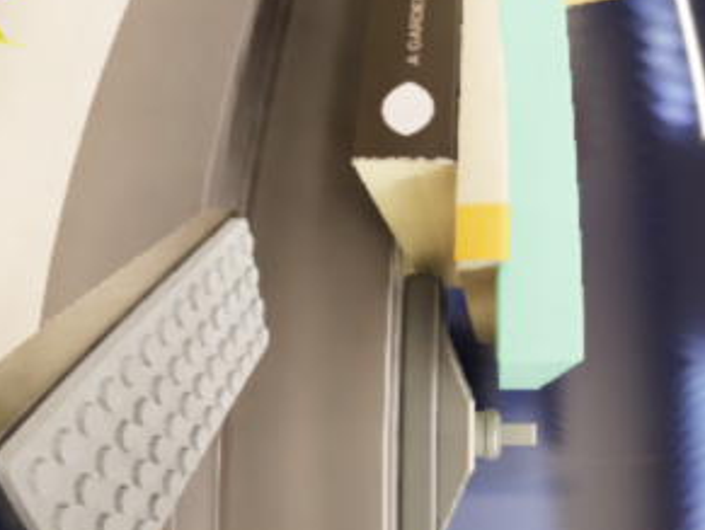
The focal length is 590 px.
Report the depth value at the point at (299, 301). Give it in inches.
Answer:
It's roughly 7.5 in from the lens.
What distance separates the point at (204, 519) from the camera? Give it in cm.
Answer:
16.8 cm, roughly.
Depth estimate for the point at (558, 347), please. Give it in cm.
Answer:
Approximately 11.0 cm.
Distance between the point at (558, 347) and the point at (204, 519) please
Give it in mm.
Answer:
approx 120 mm
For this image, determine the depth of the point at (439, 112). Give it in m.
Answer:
The point at (439, 112) sits about 0.129 m away.
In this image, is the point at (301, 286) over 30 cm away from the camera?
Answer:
No
